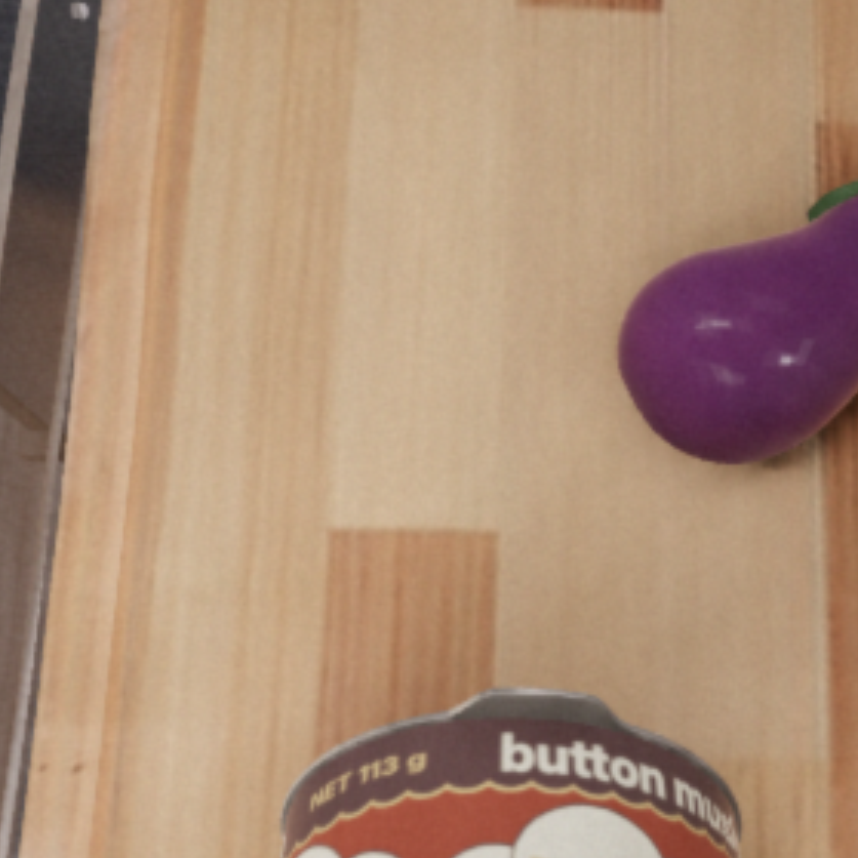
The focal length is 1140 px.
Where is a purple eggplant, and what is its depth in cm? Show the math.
Pixel: (708, 349)
Opposite edges: (778, 233), (857, 393)
Size in pixels = √((857 - 778)² + (393 - 233)²) = 178 px
Physical size ≈ 3.3 cm
Distance = focal length × physical size / size in pixels = 1140 × 3.3 / 178 = 21.1 cm
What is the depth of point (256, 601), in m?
0.203
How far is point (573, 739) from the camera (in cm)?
14.1
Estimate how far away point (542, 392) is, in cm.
21.3
